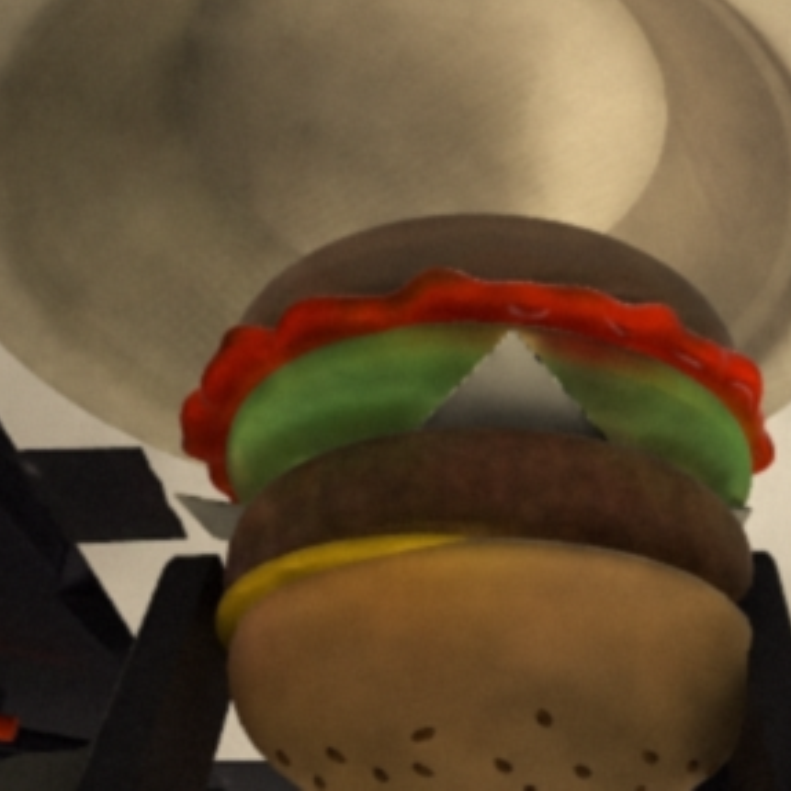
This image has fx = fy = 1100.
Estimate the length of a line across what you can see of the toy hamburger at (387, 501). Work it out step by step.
Real span ≈ 7.6 cm
Edge pixels: (179, 501), (746, 501)
Span in pixels = 746 - 179 = 567 px
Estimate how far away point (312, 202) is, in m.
0.22
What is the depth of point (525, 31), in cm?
18.8
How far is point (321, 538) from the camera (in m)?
0.12
